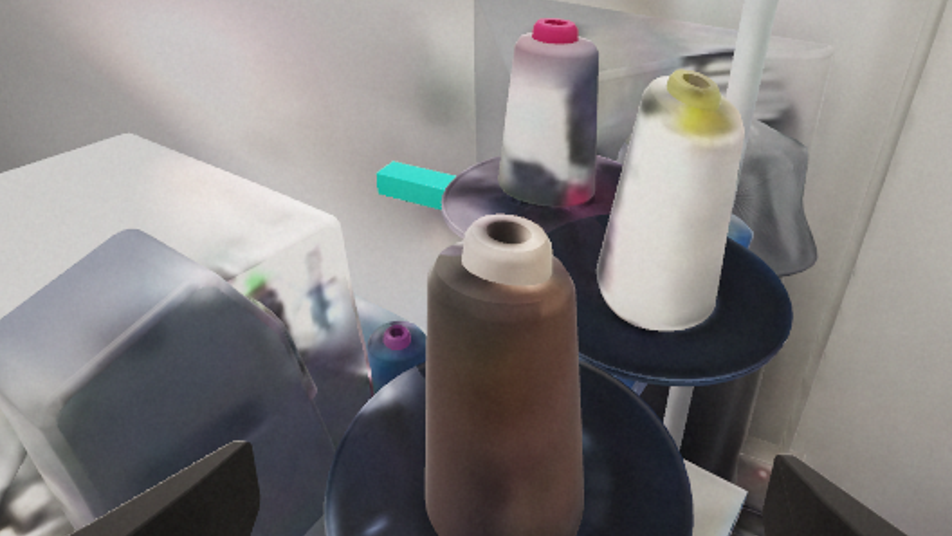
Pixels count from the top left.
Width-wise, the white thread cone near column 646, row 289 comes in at 5.5 centimeters.
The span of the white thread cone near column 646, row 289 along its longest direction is 12.8 centimeters.
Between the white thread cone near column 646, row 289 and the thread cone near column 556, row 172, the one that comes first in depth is the white thread cone.
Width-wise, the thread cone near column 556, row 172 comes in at 5.9 centimeters.
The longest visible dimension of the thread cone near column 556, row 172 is 12.3 centimeters.
